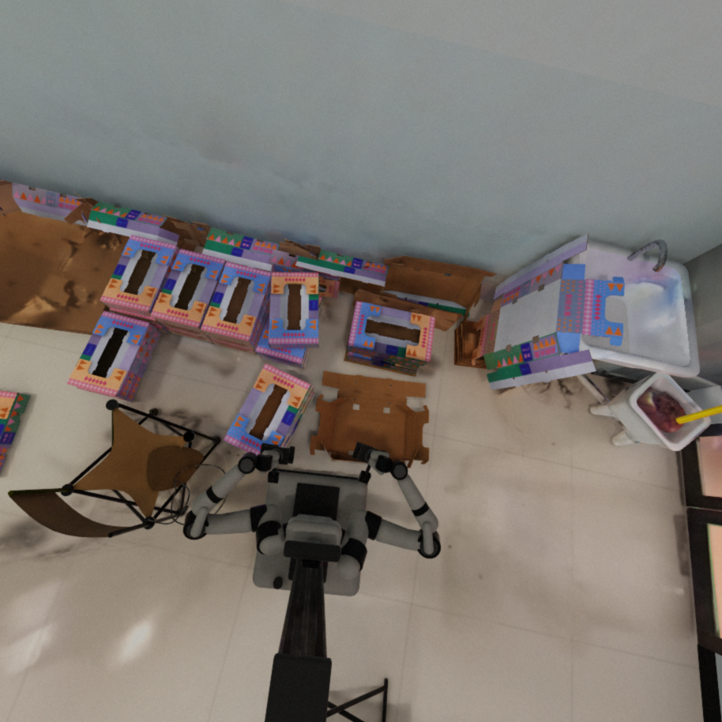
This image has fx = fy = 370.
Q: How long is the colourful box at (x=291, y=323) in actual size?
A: 0.41 m.
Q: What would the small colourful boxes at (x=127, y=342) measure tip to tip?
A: 0.39 m.
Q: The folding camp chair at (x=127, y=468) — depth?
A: 1.59 m.
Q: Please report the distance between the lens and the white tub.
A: 1.89 m.
